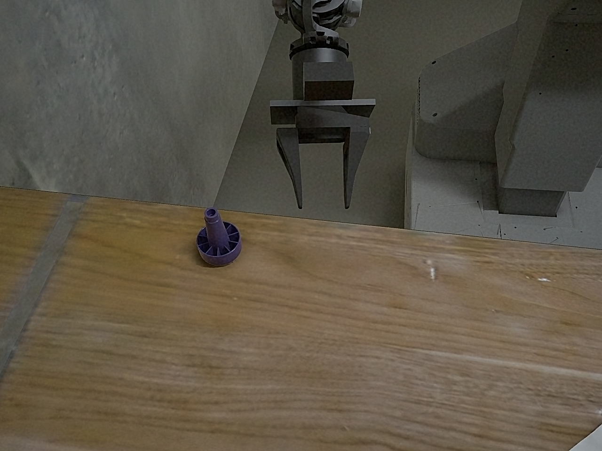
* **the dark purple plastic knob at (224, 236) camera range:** 0.476 meters
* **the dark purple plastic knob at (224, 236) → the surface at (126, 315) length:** 0.098 meters
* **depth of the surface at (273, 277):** 0.479 meters
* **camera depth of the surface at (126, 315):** 0.465 meters
